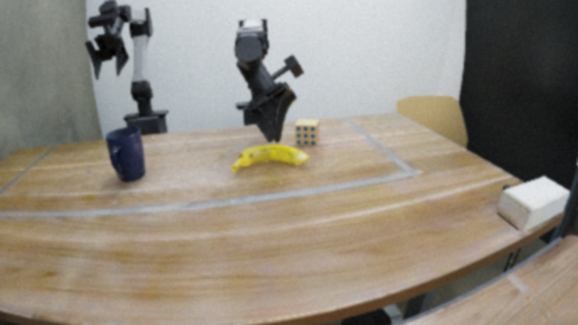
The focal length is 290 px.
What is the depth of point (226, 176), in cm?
60.0
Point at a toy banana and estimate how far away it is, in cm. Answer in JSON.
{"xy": [250, 156], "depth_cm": 64.0}
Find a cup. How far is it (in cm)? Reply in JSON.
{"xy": [131, 145], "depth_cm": 53.4}
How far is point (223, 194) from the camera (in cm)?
52.9
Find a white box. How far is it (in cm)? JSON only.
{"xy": [517, 202], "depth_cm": 38.3}
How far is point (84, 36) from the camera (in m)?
1.289
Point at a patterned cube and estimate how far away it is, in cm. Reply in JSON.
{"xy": [308, 130], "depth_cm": 74.9}
